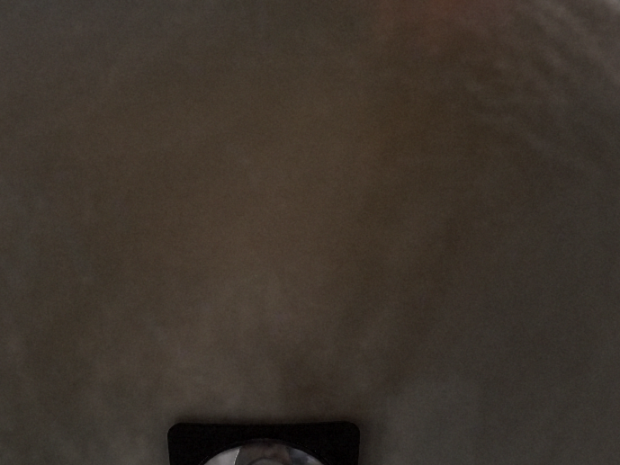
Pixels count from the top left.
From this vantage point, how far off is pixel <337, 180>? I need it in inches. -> approx. 6.2 inches
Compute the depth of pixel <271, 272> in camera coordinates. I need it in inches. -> approx. 5.7 inches
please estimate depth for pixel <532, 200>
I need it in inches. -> approx. 7.0 inches
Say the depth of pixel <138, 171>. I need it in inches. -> approx. 5.7 inches
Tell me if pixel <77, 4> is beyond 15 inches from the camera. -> no
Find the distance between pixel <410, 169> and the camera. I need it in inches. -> approx. 6.5 inches
